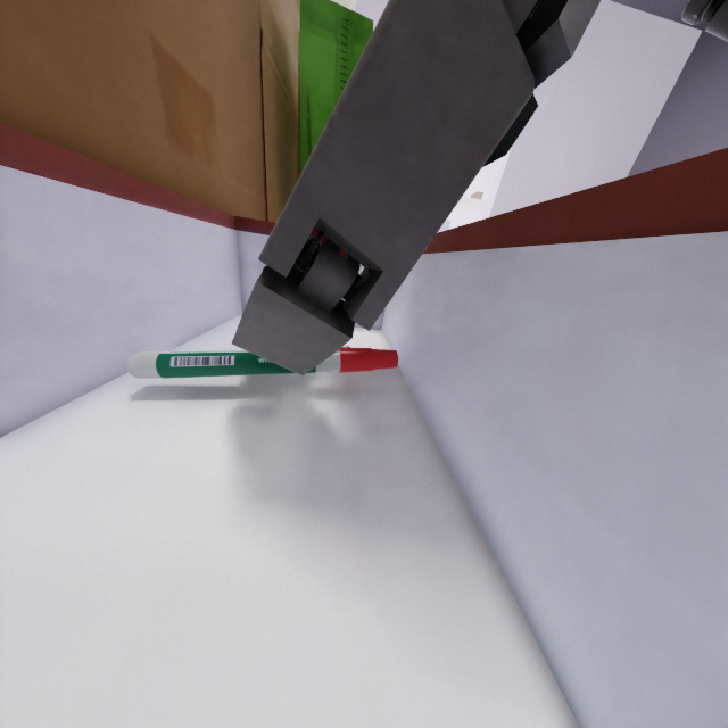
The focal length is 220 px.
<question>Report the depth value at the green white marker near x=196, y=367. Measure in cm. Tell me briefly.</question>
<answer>10.9 cm.</answer>
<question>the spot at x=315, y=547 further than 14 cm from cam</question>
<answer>no</answer>
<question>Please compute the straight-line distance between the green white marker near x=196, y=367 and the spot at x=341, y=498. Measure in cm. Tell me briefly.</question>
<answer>I get 9.4 cm.</answer>
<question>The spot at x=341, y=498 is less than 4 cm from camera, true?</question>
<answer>no</answer>
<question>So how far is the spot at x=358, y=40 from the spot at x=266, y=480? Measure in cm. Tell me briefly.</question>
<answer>49.8 cm</answer>
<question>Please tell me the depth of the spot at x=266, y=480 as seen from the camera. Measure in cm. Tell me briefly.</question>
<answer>Looks like 7.9 cm.</answer>
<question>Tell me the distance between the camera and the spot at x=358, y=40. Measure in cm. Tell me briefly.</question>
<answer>Maybe 27.7 cm.</answer>
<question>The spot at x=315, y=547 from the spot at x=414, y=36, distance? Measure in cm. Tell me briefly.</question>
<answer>Estimated: 12.4 cm.</answer>
